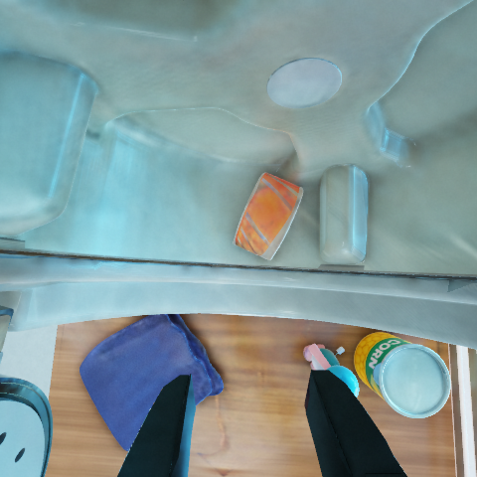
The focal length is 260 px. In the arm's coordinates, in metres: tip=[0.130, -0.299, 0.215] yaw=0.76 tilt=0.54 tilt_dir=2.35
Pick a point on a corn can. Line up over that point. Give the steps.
Corn can: pixel (423, 395)
Where the gripper would land: (239, 314)
Error right in the picture ≈ 0.172 m
Error up in the picture ≈ -0.064 m
Picture right, in the arm's axes = (cos(yaw), sin(yaw)) = (cos(0.76), sin(0.76)) = (0.725, 0.689)
Picture up, in the arm's axes = (-sin(yaw), cos(yaw)) = (-0.689, 0.725)
Move = error right × picture right + error up × picture up = 0.172 × (0.725, 0.689) + (-0.064) × (-0.689, 0.725) = (0.169, 0.072) m
New position = tip + move = (0.130, -0.299) + (0.169, 0.072) = (0.299, -0.227) m
Distance to move = √(0.169² + 0.072²) = 0.184 m
Lined up before moving (within 0.02 m)? 0.184 ≥ 0.02, so no
